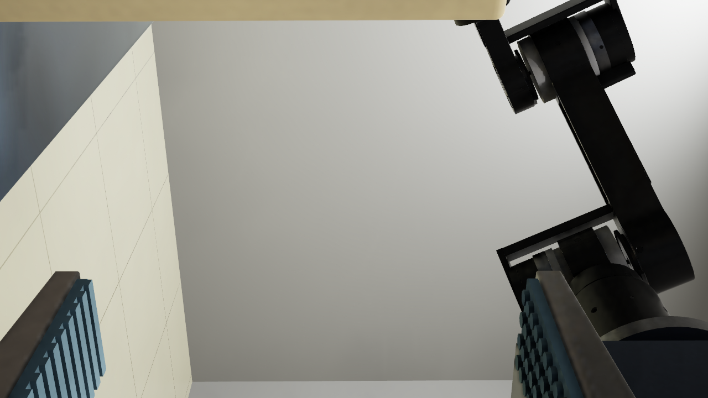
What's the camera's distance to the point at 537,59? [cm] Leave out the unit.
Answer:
93.3
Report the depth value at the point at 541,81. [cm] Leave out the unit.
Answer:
93.6
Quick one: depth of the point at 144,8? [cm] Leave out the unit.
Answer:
25.8
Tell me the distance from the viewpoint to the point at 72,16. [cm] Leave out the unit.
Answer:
26.0
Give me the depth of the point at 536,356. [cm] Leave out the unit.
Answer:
15.5
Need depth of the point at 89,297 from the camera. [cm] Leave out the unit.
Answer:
16.4
